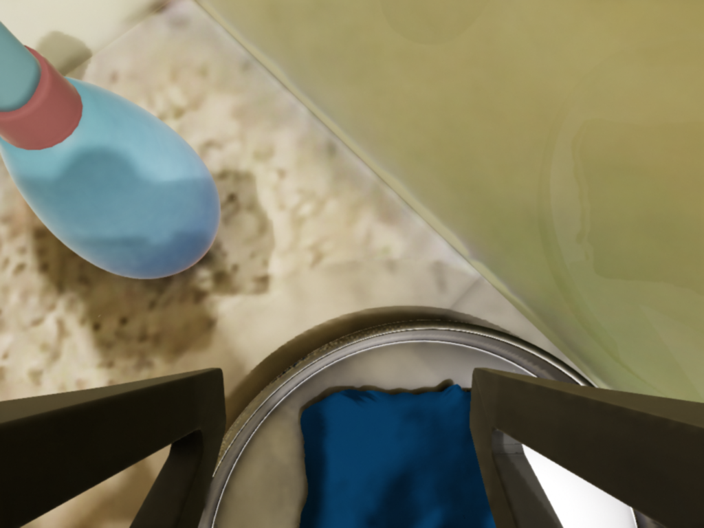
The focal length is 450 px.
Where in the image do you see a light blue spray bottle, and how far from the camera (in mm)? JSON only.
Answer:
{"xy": [128, 219], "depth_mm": 196}

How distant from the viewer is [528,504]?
0.246 ft

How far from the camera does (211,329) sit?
277mm

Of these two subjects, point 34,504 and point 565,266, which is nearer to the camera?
point 34,504

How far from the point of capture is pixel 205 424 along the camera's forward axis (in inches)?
3.35

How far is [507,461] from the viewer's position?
0.081 meters

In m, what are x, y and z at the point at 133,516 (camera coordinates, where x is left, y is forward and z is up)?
(0.123, 0.252, -0.142)

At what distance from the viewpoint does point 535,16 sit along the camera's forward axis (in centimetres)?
13.3

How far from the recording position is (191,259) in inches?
10.03

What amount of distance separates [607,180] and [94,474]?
169 mm

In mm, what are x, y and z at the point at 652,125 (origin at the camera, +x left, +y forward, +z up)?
(-88, 130, 40)

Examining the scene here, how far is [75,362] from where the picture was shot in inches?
10.56

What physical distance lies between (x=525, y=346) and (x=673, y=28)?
7.30 inches

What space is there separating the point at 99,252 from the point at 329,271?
0.132 m

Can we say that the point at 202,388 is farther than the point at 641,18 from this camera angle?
No

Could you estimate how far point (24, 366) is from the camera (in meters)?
0.266

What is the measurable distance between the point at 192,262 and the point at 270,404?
0.094 m

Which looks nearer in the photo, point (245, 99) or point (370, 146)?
point (370, 146)
